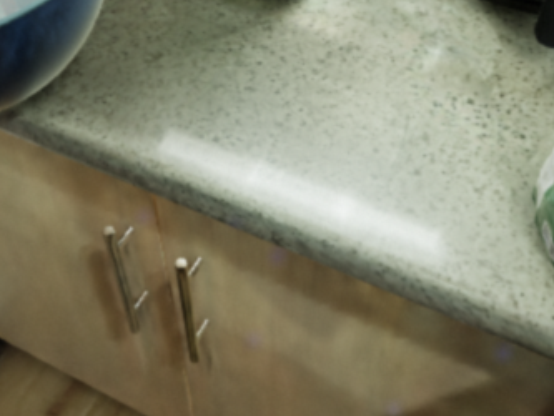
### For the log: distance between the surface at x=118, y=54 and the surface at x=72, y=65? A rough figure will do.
4 cm.

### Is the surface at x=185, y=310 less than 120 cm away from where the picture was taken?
Yep.

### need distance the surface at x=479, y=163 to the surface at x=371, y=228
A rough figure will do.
11 cm.

